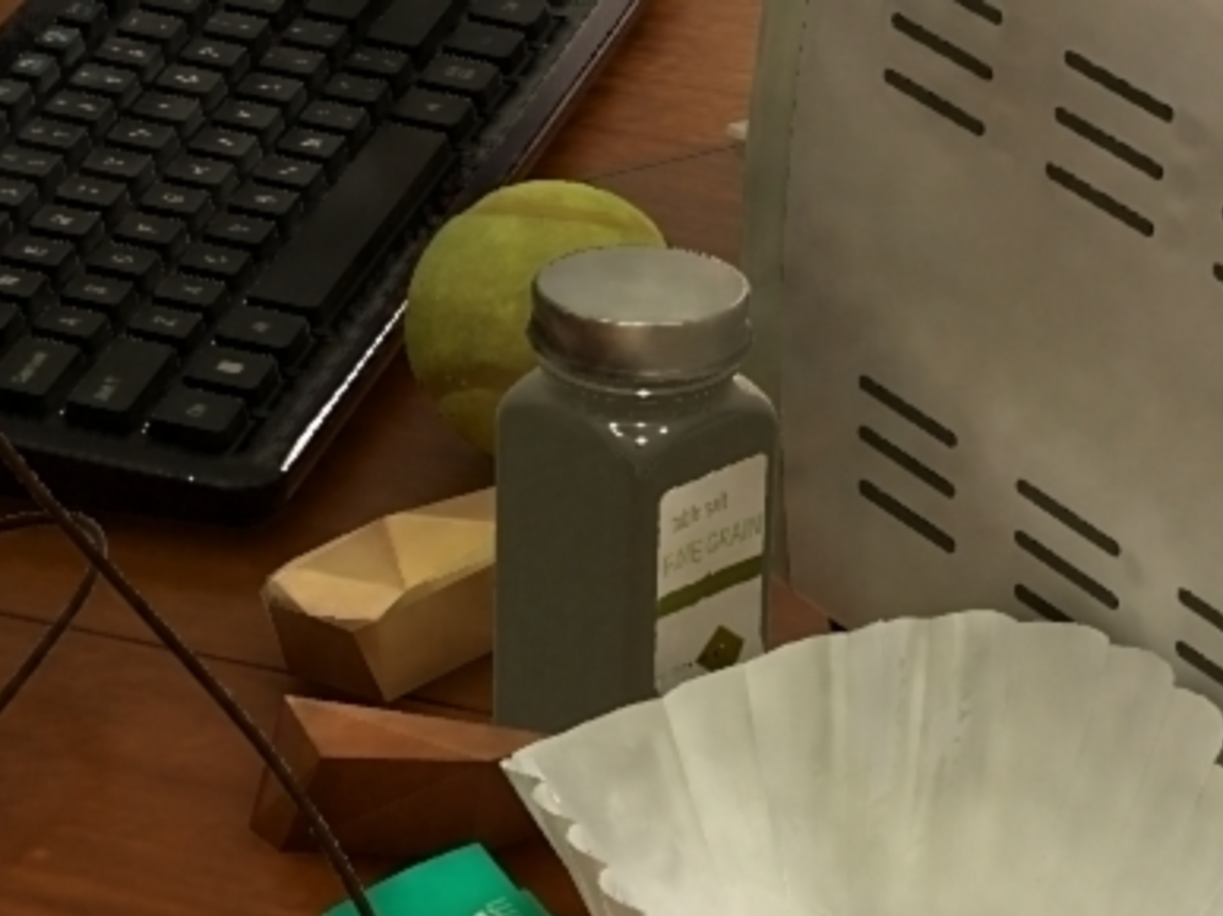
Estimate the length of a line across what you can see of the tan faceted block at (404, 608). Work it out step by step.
Physical span ≈ 3.5 cm
Edges: (367, 524), (435, 678)
Span in the image = √((435 - 367)² + (678 - 524)²) = 168 px
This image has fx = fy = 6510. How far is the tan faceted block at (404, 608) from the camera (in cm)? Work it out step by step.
Depth = focal length · physical span / span in the image = 6510 · 3.5 / 168 = 135.6 cm
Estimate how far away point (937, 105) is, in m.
1.248
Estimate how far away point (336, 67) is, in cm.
161.4
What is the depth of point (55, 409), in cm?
142.3
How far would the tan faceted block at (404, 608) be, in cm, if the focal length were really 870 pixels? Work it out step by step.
Depth = focal length · physical span / span in the image = 870 · 3.5 / 168 = 18.1 cm
